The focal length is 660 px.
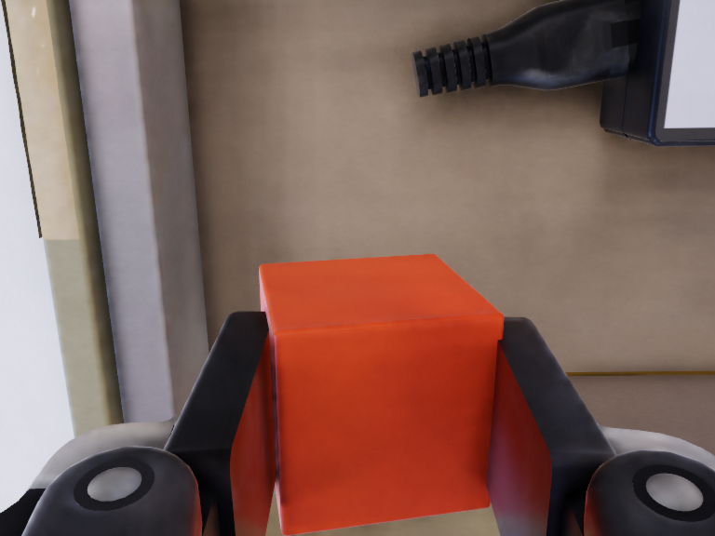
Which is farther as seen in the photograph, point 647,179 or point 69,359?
point 647,179

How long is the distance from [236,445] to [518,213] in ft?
0.405

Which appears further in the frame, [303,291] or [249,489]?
[303,291]

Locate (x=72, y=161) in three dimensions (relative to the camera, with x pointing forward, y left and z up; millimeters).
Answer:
(124, 54, 20)

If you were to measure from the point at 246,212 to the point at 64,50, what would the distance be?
61mm

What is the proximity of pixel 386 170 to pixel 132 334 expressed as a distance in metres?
0.072

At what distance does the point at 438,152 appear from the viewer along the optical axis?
0.165 m

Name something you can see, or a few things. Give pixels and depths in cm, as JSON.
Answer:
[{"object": "red cube", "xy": [370, 410], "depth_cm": 8.4}]

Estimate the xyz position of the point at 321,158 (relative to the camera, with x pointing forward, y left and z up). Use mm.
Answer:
(166, 9, 27)

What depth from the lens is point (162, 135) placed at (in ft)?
0.455

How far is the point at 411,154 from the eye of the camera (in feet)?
0.543

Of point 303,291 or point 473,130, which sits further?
point 473,130

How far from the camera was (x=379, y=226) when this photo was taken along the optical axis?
0.171 metres

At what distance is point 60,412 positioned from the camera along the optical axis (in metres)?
0.189

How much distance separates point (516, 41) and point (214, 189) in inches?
3.16

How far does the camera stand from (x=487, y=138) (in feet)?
0.539

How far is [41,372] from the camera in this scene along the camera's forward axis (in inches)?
7.30

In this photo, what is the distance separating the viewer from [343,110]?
16.2 centimetres
